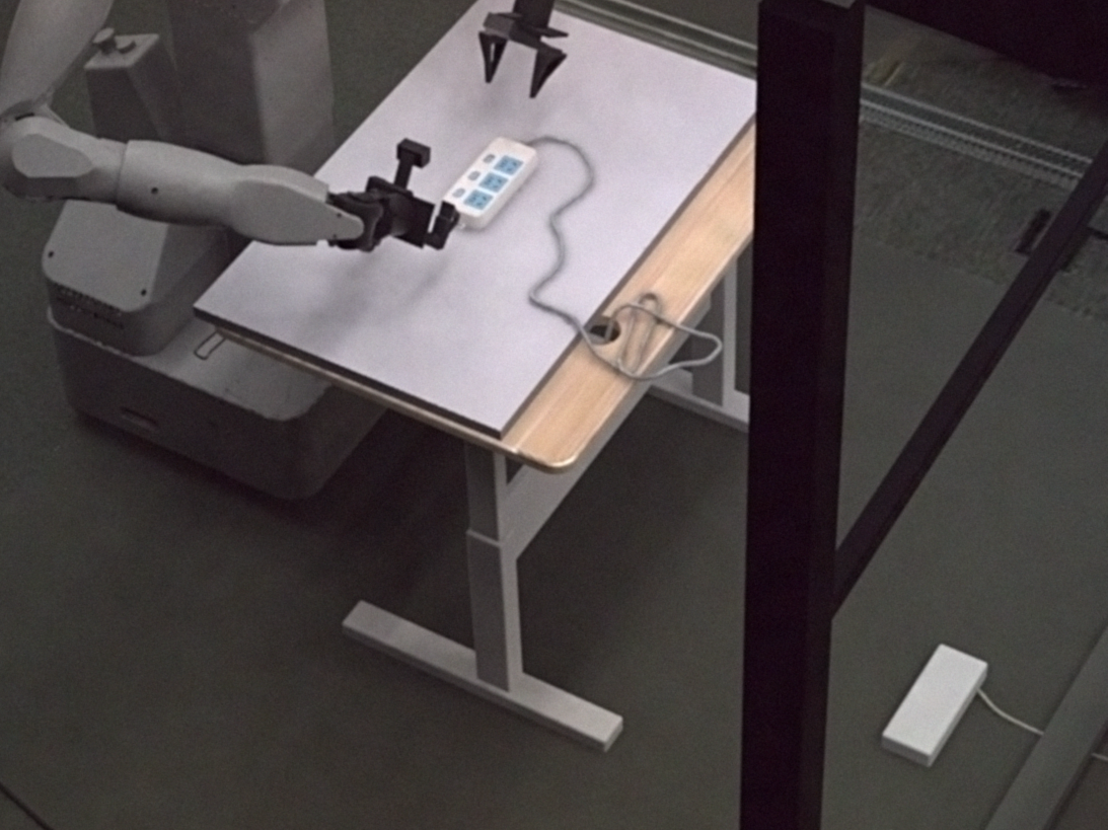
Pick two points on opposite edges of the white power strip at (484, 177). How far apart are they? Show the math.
Real span ≈ 7.6 cm
Endpoints: (471, 166), (508, 199)
Apparent span = √((508 − 471)² + (199 − 166)²) = 50 px
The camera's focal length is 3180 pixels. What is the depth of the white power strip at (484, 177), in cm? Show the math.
Depth = focal length × real span / apparent span = 3180 × 7.6 / 50 = 483.4 cm
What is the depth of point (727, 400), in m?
5.185
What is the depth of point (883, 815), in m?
4.645
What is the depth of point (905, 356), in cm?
528.5
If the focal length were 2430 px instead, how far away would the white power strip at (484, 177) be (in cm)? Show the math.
Depth = focal length × real span / apparent span = 2430 × 7.6 / 50 = 369.4 cm
